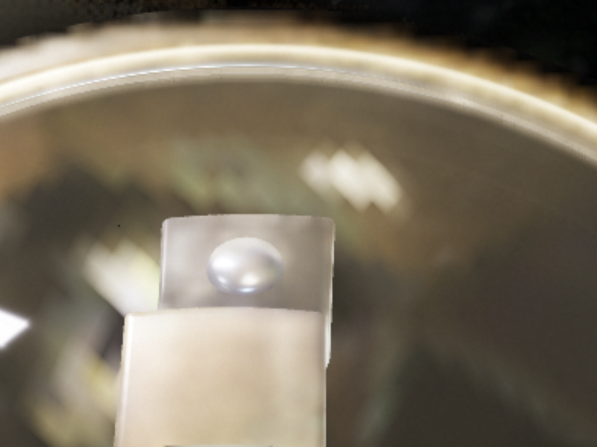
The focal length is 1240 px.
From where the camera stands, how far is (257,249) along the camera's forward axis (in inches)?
5.33

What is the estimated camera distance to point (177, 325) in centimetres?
10.3

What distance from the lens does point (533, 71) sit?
162 mm

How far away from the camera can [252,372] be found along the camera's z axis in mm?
100

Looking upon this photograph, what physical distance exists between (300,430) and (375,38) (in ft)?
0.259

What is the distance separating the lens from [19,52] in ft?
0.536

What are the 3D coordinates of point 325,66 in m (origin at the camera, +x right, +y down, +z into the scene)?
(0.004, -0.021, 0.163)

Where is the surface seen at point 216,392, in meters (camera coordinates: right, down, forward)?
(-0.007, 0.014, 0.099)

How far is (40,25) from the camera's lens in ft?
0.591

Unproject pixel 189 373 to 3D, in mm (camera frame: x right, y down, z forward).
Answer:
(-9, 12, 100)

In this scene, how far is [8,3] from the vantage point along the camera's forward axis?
0.182m

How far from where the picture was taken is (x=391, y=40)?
0.164 metres

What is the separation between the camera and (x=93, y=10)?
7.16 inches
